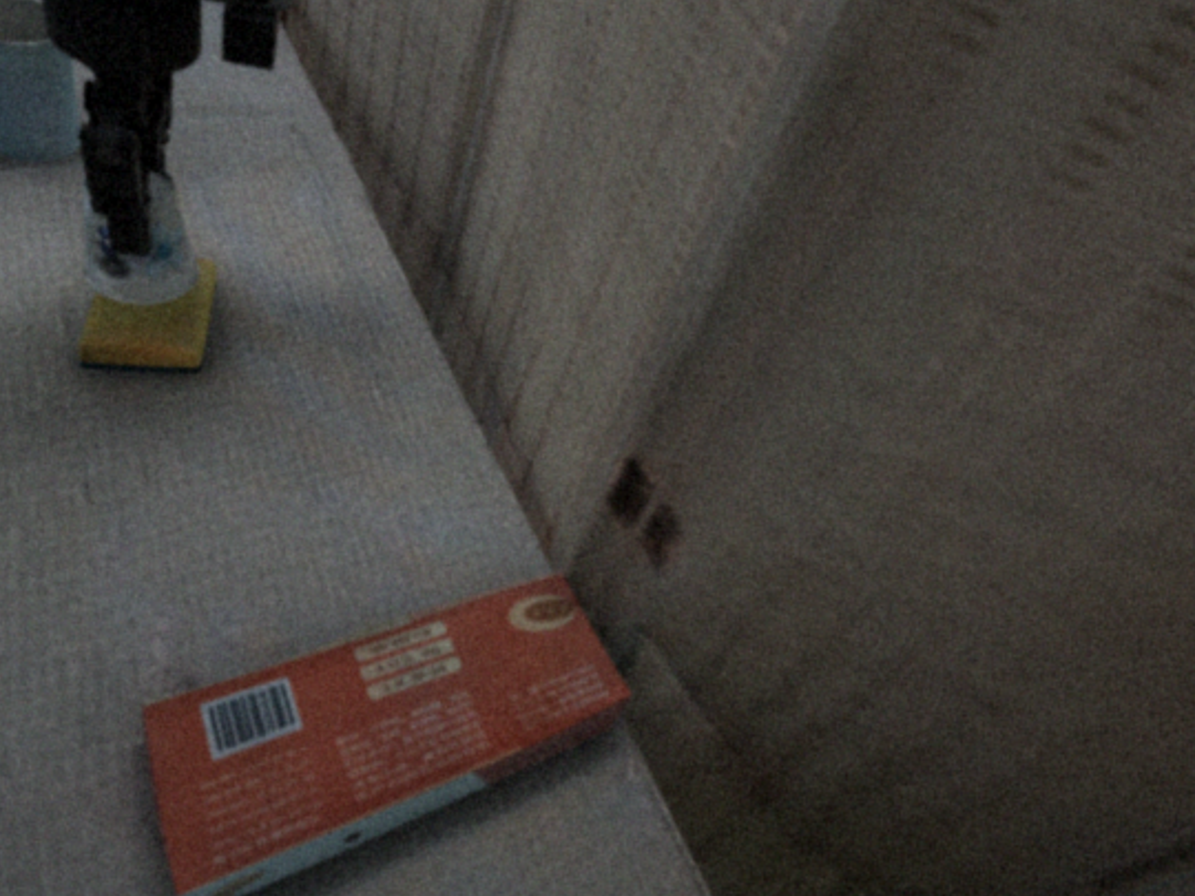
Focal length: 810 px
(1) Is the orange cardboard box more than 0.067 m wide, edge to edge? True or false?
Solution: True.
